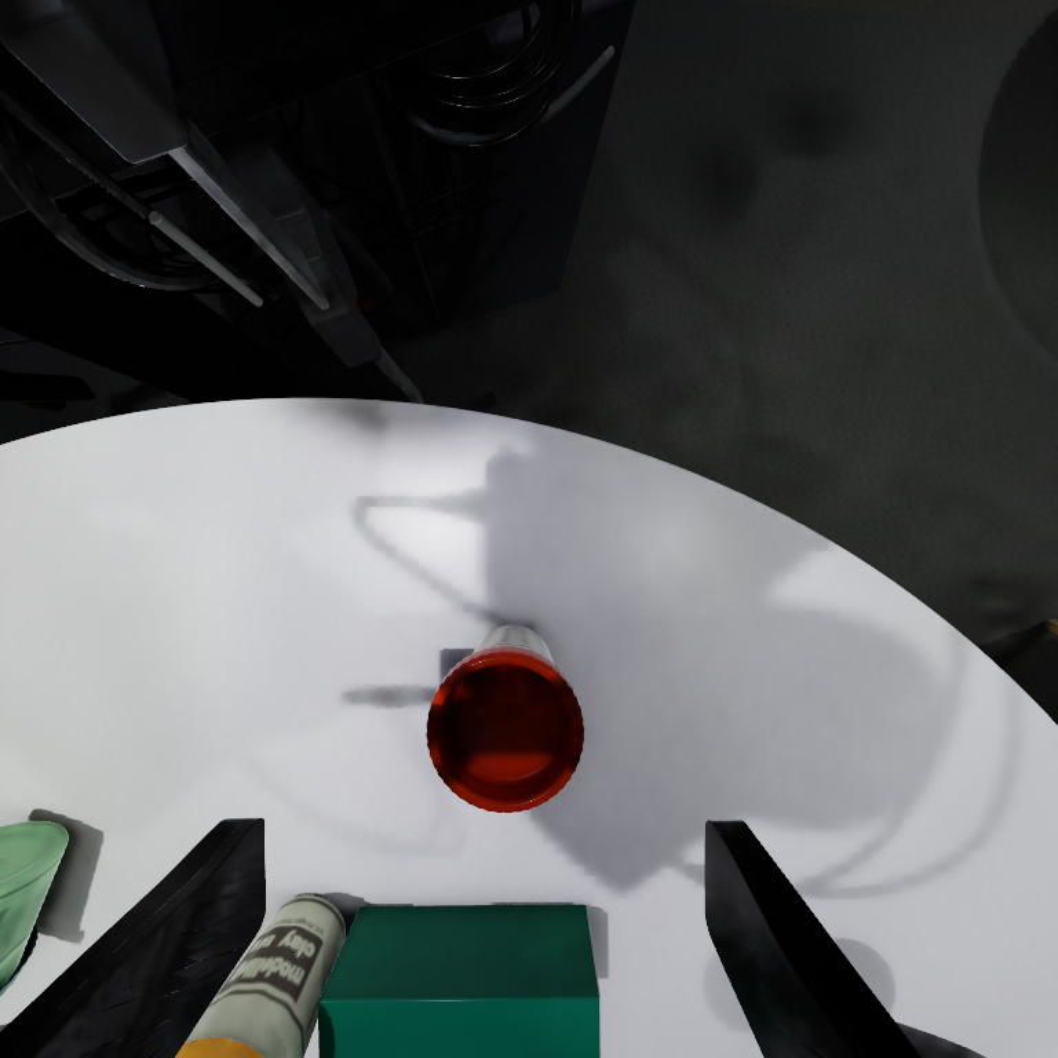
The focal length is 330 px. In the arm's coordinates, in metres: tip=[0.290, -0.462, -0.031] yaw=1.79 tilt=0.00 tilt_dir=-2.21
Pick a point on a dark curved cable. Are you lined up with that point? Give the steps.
Dark curved cable: at (28, 185)
Going straight down, the gripper lands at: (505, 720)
Gap right in the image ≈ -0.139 m
Gap up in the image ≈ 0.165 m
Image right, in the arm's axes = (cos(yaw), sin(yaw)) = (cos(1.79), sin(1.79)) = (-0.217, 0.976)
Image up, in the arm's axes = (-sin(yaw), cos(yaw)) = (-0.976, -0.217)
Move = gap right × image right + gap up × image up = -0.139 × (-0.217, 0.976) + 0.165 × (-0.976, -0.217) = (-0.131, -0.171) m
Target = tip + move = (0.290, -0.462) + (-0.131, -0.171) = (0.159, -0.633) m
Length of the move = √((-0.131)² + (-0.171)²) = 0.215 m
Lined up (within 0.02 m)? 0.215 ≥ 0.02, so no
